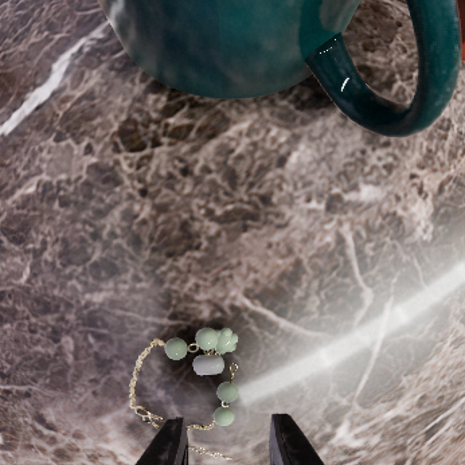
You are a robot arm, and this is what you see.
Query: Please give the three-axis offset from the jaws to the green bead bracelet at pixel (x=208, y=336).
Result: Left by 0.6cm / up by 1.8cm / forward by 2.6cm
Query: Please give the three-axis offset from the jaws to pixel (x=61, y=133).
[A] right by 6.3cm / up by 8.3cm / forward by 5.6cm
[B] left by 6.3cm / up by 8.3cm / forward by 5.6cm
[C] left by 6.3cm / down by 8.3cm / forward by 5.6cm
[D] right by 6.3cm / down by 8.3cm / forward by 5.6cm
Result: B
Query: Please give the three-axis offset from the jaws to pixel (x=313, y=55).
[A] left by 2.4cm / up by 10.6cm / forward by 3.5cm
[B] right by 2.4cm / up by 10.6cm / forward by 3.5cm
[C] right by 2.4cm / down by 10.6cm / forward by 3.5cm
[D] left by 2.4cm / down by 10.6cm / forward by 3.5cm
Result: B
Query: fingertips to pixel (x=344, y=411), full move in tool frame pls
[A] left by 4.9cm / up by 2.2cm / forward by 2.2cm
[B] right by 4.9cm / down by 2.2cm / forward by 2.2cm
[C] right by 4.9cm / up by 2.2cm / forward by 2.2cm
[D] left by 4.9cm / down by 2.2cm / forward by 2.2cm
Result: B
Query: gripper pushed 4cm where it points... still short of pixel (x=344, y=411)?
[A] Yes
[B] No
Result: B
